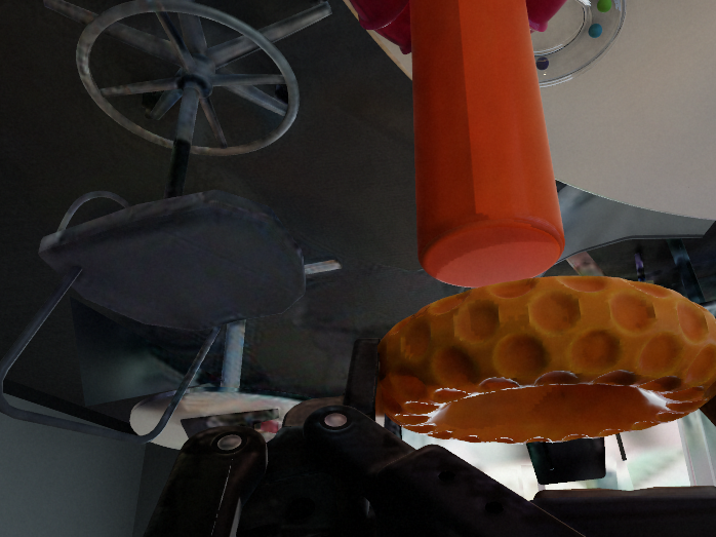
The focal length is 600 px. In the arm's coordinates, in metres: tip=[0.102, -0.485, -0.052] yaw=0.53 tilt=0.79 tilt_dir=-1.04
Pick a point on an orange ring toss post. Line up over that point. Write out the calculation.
Orange ring toss post: at (484, 60)
Spot straight below the gripper: (522, 280)
Offset right in the image ≈ -0.011 m
Offset up in the image ≈ 0.033 m
Image right, in the arm's axes = (cos(yaw), sin(yaw)) = (cos(0.53), sin(0.53)) = (0.863, 0.506)
Image up, in the arm's axes = (-sin(yaw), cos(yaw)) = (-0.506, 0.863)
Move = offset right * image right + offset up * image up = -0.011 * (0.863, 0.506) + 0.033 * (-0.506, 0.863) = (-0.026, 0.023) m
Target = tip + move = (0.102, -0.485) + (-0.026, 0.023) = (0.076, -0.462) m
Distance to move = sqrt((-0.026)^2 + 0.023^2) = 0.035 m
Lined up before the move (within 0.02 m)? 0.035 >= 0.02, so no
